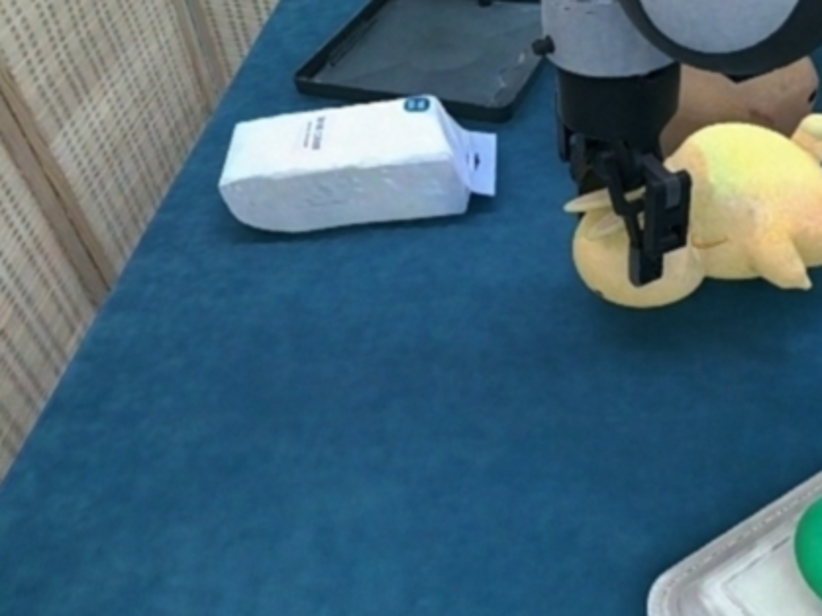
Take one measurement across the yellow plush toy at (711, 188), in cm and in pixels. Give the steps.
Real size: about 11.2 cm
Edges: (705, 127), (722, 278)
Size in pixels = sqrt((722 - 705)^2 + (278 - 127)^2) = 152 px
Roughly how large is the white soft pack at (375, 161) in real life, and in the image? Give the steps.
Real size: about 27.0 cm
Edges: (219, 179), (496, 148)
Size in pixels = sqrt((496 - 219)^2 + (179 - 148)^2) = 279 px
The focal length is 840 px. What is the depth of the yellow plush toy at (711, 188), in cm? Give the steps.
Distance from the camera = focal length * real size / size in pixels = 840 * 11.2 / 152 = 61.9 cm
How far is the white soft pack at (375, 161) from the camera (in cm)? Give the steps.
Distance from the camera = focal length * real size / size in pixels = 840 * 27.0 / 279 = 81.3 cm
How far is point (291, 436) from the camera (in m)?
0.632
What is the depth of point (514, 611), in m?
0.504
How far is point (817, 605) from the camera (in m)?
0.421
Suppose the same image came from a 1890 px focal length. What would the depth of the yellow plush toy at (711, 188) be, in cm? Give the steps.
Distance from the camera = focal length * real size / size in pixels = 1890 * 11.2 / 152 = 139.3 cm
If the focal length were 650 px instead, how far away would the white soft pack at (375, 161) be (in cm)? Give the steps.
Distance from the camera = focal length * real size / size in pixels = 650 * 27.0 / 279 = 62.9 cm
